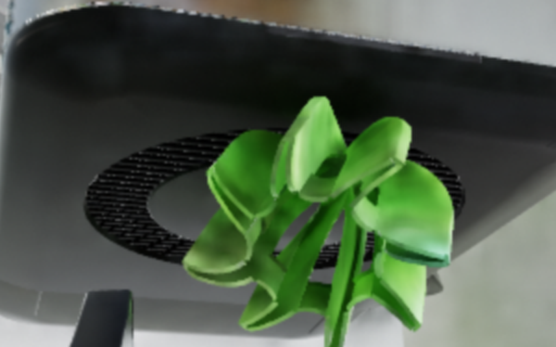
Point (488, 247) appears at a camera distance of 36.0 in.
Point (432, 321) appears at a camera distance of 36.8 in.
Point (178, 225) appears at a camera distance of 12.6 in.
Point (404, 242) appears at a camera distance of 8.0 in.
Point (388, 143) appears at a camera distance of 8.4 in.
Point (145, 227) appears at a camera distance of 12.8 in.
